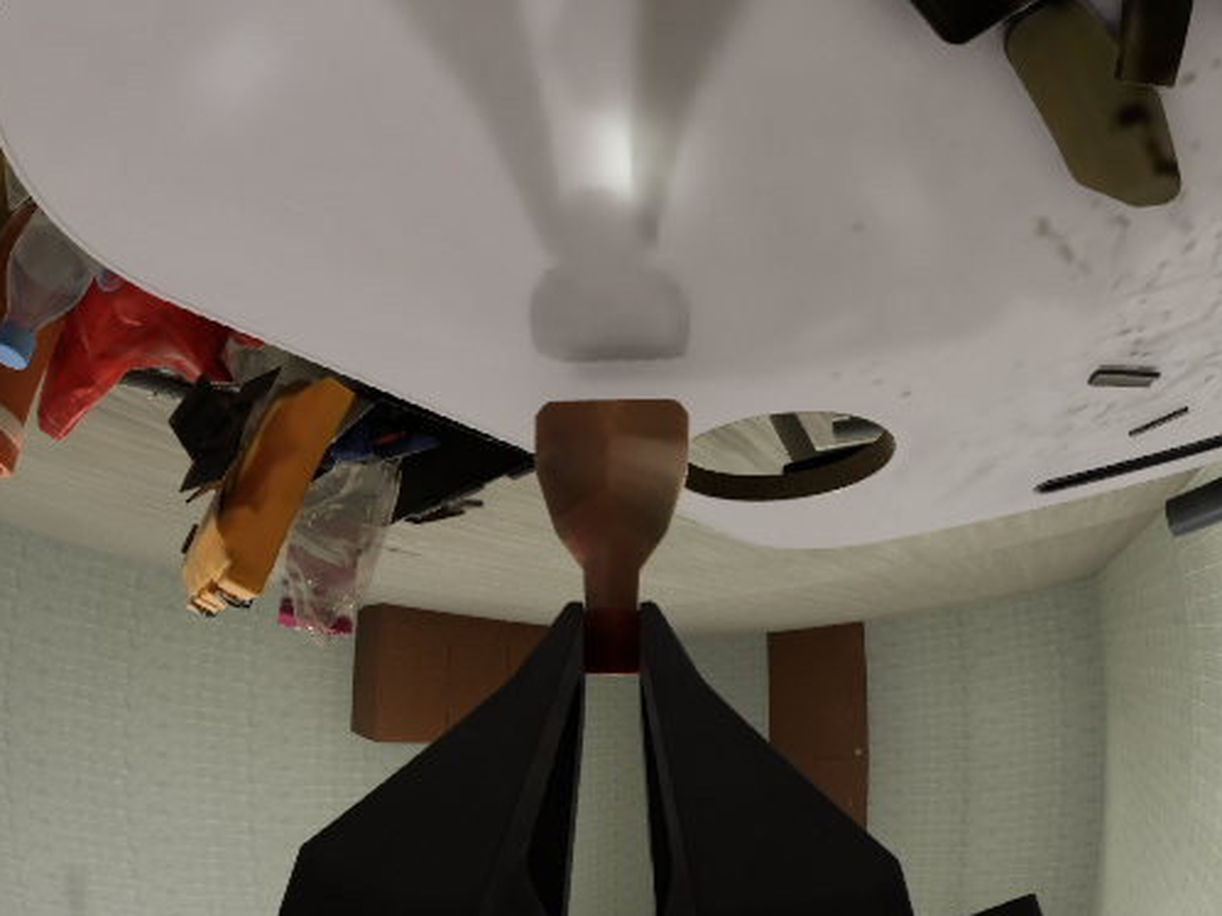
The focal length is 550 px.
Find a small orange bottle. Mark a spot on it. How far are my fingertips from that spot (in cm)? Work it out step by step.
Where the fingertips would meet: pixel (612, 623), depth: about 11.1 cm
Small orange bottle: pixel (613, 454), depth: about 11.3 cm
Ahead = object depth - fingertip depth = 11.3 - 11.1 = 0.2 cm
Right of the fingertips: about 0.0 cm
Down from the fingertips: about -3.5 cm
Total distance = sqrt(ahead^2 + right^2 + down^2) = sqrt(0.2^2 + 0.0^2 + (-3.5)^2) = 3.5 cm
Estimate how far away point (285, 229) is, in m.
0.080
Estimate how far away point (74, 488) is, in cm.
99.7
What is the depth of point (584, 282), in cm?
10.1
